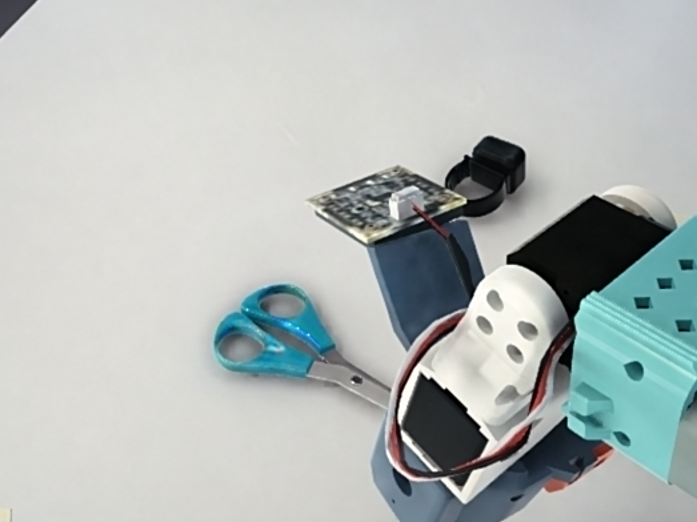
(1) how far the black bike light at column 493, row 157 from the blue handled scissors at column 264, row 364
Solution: Approximately 7.1 in.
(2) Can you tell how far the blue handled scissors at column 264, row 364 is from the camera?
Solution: Roughly 18.2 in from the viewpoint.
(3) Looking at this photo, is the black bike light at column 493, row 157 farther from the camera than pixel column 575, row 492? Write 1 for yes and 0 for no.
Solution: 1
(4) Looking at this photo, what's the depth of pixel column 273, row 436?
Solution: Roughly 17.5 in.
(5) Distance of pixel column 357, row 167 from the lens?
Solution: 22.6 in.
